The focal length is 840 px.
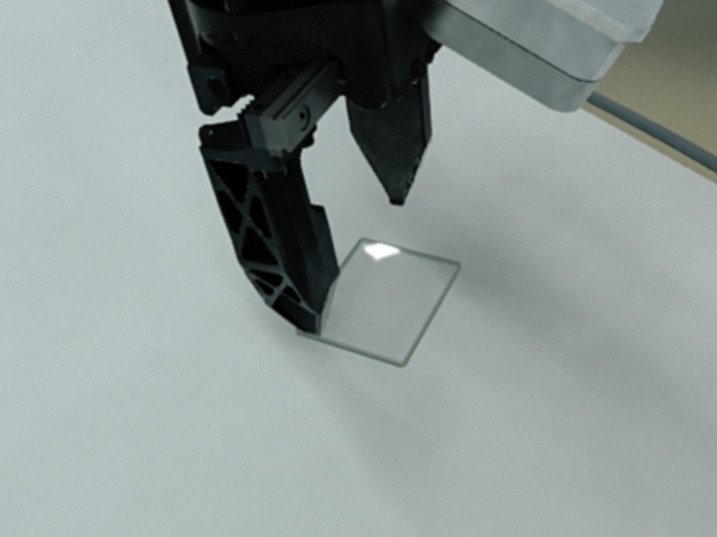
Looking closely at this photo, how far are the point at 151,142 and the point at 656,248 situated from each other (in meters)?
0.220

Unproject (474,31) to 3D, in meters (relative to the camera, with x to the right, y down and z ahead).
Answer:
(0.025, -0.051, 0.179)

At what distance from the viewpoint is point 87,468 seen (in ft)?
0.821

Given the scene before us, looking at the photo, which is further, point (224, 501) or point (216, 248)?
point (216, 248)

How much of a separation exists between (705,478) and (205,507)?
13.6cm

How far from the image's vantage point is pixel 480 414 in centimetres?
25.2

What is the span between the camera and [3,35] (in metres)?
0.475

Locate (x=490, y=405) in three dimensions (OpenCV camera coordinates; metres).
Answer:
(0.039, 0.041, 0.254)

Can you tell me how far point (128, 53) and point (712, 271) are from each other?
31.1cm

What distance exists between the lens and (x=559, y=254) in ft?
0.980

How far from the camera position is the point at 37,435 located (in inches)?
10.29

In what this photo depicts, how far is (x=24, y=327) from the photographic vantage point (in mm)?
297

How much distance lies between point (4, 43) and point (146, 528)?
338 mm

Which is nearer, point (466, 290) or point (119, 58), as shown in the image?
point (466, 290)

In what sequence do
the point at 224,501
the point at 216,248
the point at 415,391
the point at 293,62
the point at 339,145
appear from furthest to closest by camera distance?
the point at 339,145 > the point at 216,248 > the point at 415,391 > the point at 224,501 > the point at 293,62

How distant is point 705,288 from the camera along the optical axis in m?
0.281

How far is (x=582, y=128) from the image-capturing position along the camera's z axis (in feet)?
1.158
